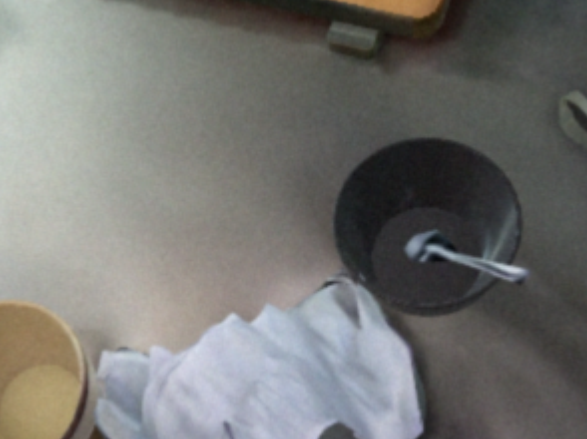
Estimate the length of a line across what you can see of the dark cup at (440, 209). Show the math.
True size: about 9.8 cm
Edges: (363, 287), (491, 159)
Size in pixels = sqrt((491 - 363)^2 + (287 - 159)^2) = 181 px
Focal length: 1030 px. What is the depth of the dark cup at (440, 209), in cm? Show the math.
Depth = focal length * true size / size in pixels = 1030 * 9.8 / 181 = 55.8 cm
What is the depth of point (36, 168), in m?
0.703
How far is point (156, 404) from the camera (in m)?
0.544
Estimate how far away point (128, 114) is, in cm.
70.0
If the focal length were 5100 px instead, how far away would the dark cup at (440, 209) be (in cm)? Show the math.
Depth = focal length * true size / size in pixels = 5100 * 9.8 / 181 = 276.1 cm
